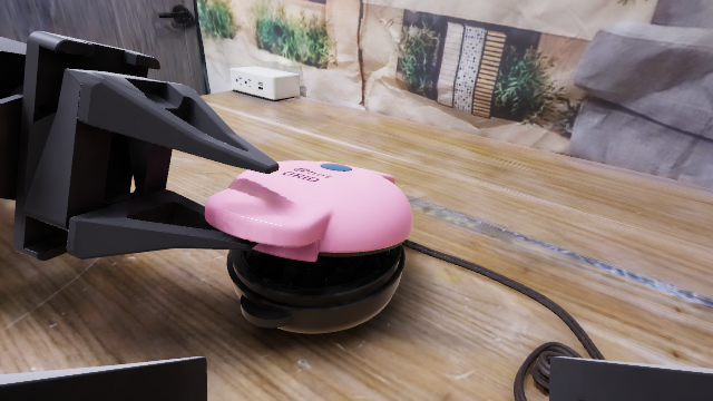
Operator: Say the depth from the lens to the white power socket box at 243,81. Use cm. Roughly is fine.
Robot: 82 cm from the camera.
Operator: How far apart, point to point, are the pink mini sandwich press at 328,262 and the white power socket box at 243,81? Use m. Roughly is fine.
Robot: Best guess: 0.67 m.
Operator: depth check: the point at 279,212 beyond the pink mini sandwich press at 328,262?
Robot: No
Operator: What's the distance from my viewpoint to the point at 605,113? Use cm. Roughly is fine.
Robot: It's 51 cm away.
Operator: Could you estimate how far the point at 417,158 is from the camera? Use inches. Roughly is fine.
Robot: Roughly 21 in from the viewpoint.
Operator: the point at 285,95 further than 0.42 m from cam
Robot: Yes
